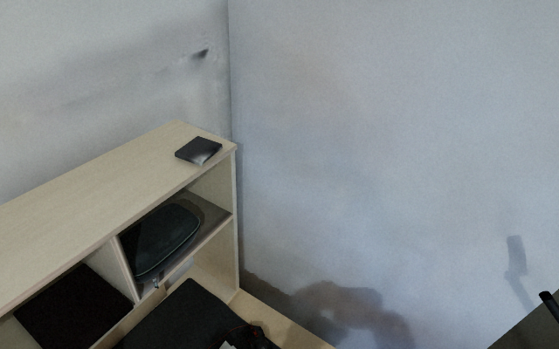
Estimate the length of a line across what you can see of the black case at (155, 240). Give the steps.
Physical span: about 14.4 cm
Edges: (134, 225), (177, 256)
Span in pixels = sqrt((177 - 134)^2 + (256 - 225)^2) = 53 px
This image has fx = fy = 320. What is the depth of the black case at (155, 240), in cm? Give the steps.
Depth = focal length * physical span / span in pixels = 320 * 14.4 / 53 = 86.9 cm
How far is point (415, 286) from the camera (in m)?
1.307
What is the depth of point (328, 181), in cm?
127.1
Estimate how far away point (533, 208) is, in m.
0.919
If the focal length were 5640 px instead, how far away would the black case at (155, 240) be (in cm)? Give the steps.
Depth = focal length * physical span / span in pixels = 5640 * 14.4 / 53 = 1532.4 cm
